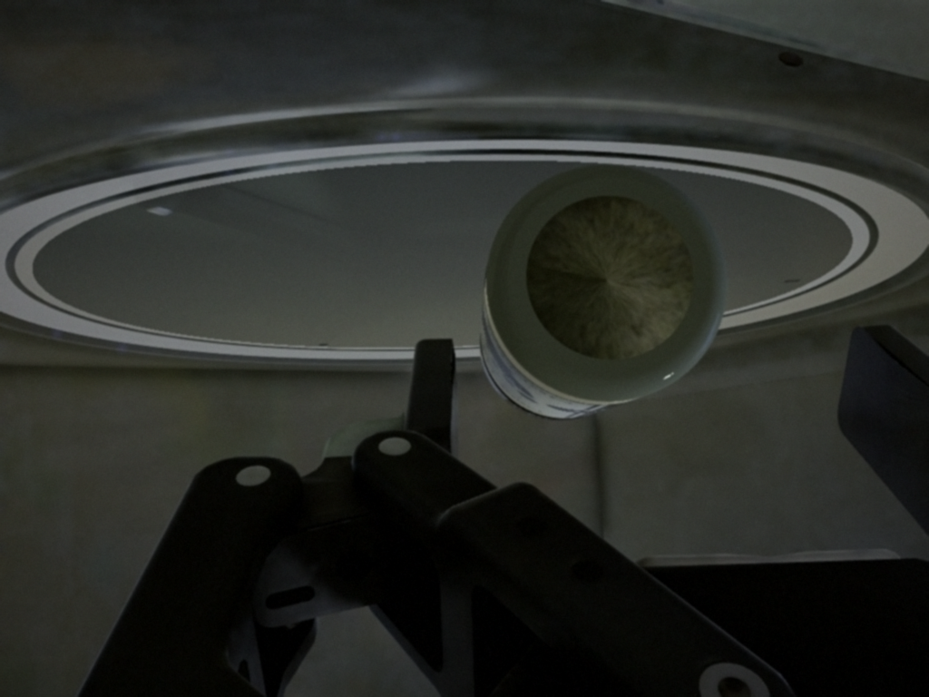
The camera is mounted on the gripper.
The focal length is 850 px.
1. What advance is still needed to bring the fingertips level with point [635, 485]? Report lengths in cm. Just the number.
24
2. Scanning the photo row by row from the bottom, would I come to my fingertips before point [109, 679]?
No.
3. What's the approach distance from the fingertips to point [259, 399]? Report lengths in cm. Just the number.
21
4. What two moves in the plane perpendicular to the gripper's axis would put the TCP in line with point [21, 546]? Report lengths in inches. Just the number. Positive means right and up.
[-9, -6]
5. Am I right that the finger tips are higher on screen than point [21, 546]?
Yes.
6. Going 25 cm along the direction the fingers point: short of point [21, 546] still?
No.
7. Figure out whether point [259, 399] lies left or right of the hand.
left
